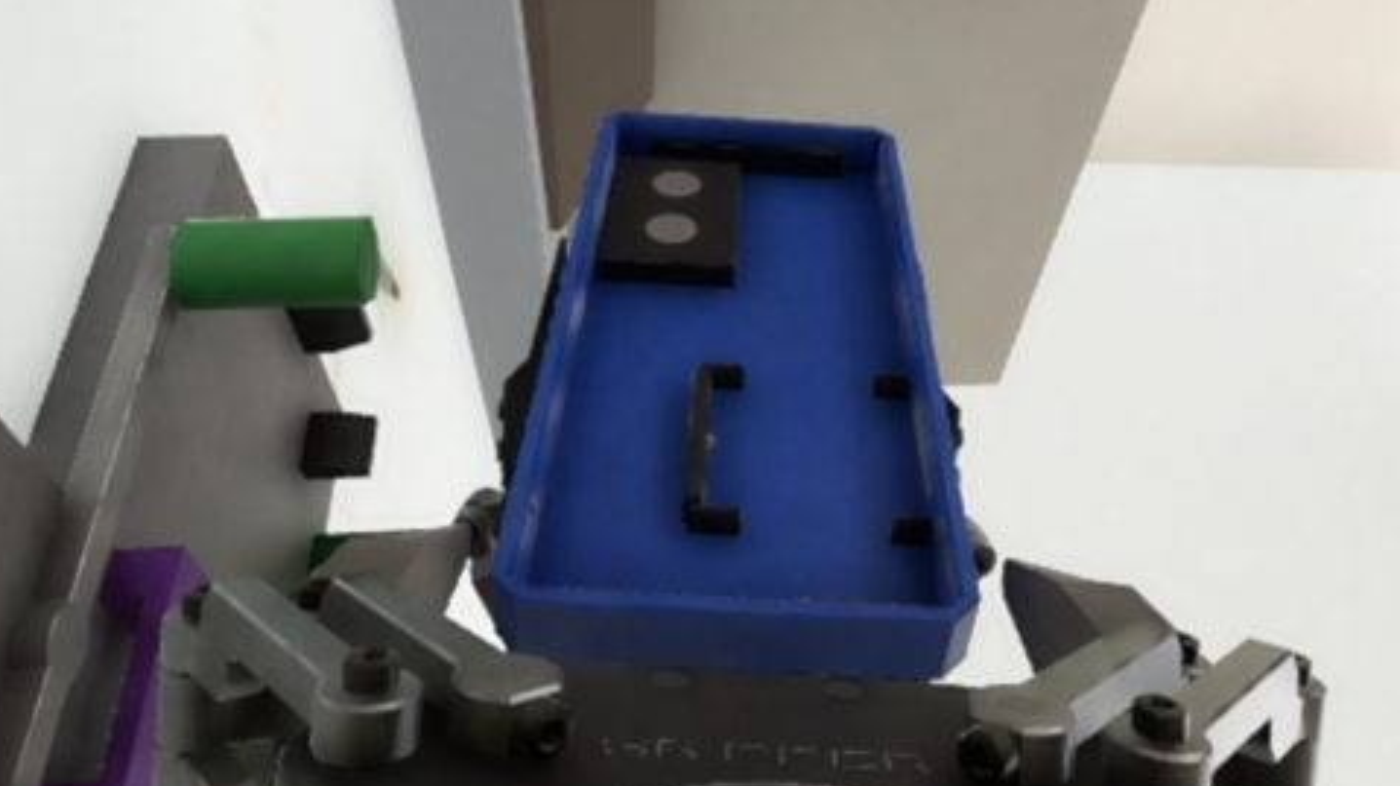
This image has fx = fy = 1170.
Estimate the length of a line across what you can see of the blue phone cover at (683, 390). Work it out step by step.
Actual size ~ 8.4 cm
Edge pixels: (535, 382), (943, 404)
Size in the image = sqrt((943 - 535)**2 + (404 - 382)**2) = 409 px
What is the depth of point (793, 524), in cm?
23.0
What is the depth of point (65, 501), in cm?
17.9
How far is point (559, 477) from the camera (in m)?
0.236
